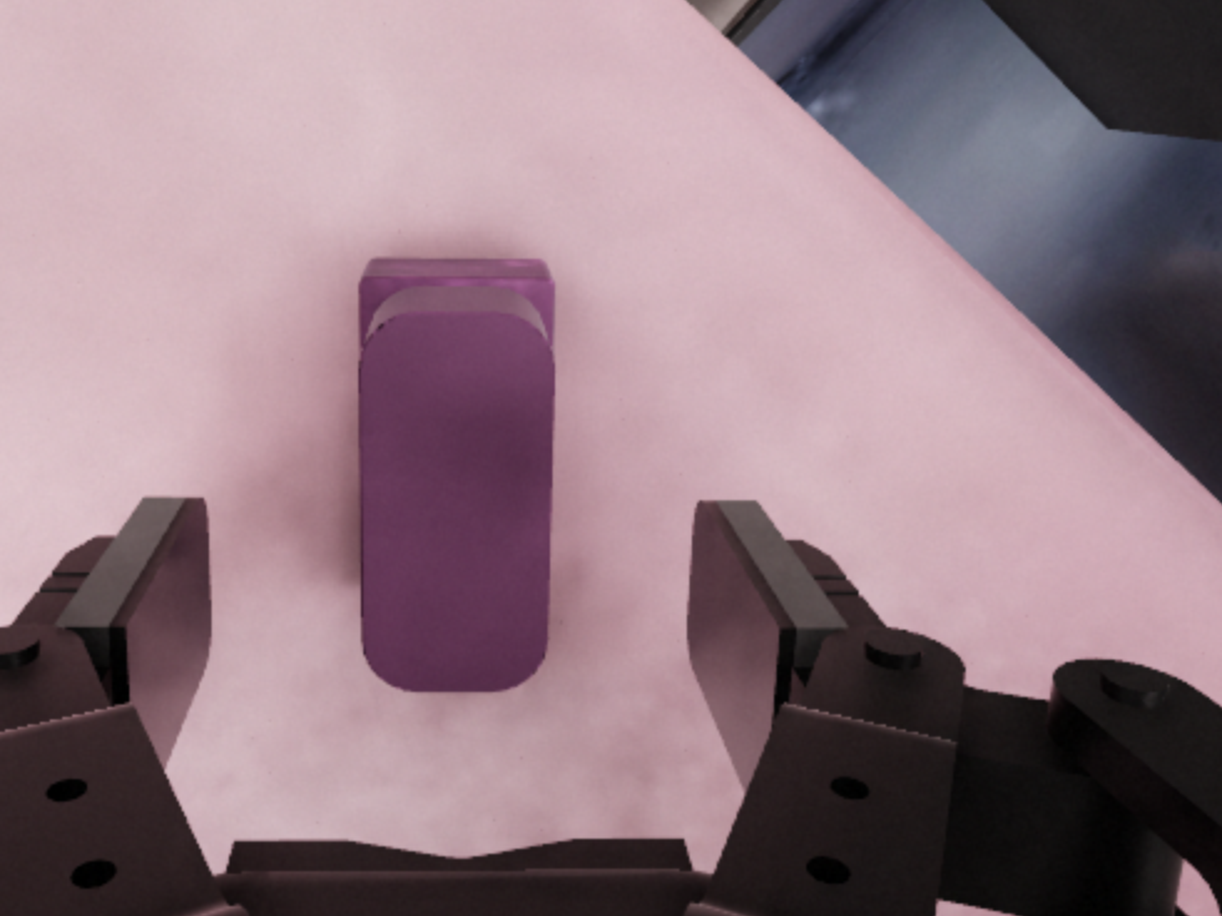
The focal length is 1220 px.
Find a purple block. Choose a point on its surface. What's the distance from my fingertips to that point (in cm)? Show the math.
Where the fingertips would meet: at (451, 577), depth ≈ 15.0 cm
Purple block: at (479, 486), depth ≈ 18.0 cm
Ahead = object depth - fingertip depth = 18.0 - 15.0 = 3.0 cm
Right of the fingertips ≈ 0.3 cm
Down from the fingertips ≈ -0.8 cm
Distance = sqrt(ahead^2 + right^2 + down^2) = sqrt(3.0^2 + 0.3^2 + (-0.8)^2) = 3.1 cm
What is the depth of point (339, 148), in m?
0.21
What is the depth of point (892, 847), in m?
0.07
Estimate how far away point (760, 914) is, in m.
0.07
